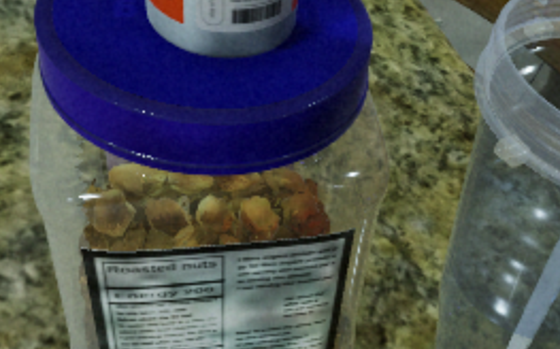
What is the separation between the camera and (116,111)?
0.27 metres

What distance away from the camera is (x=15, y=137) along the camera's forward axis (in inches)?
19.83

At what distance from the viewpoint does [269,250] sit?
30.9 centimetres

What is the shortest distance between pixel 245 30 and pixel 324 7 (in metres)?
0.05

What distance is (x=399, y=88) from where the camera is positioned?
1.841ft

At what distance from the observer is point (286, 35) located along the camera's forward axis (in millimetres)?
290

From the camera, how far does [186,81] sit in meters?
0.28

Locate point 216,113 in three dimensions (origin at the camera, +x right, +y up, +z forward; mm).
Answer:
(-19, 18, 265)

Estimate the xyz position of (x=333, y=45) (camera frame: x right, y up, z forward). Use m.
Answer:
(0.019, 0.044, 0.295)

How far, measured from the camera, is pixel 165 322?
0.33 metres

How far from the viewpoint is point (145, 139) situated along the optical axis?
0.893 feet

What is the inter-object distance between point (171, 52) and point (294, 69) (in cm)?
4.0

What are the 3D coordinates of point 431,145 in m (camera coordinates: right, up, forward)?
(0.095, 0.018, 0.523)

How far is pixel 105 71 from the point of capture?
0.28 meters
